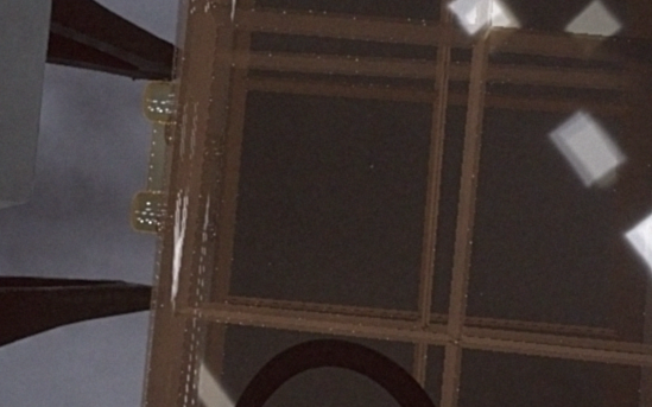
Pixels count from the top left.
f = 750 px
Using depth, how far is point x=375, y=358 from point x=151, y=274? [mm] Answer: 135
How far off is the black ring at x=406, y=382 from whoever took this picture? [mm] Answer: 141
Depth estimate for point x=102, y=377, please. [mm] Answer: 255
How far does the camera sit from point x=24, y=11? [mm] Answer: 95
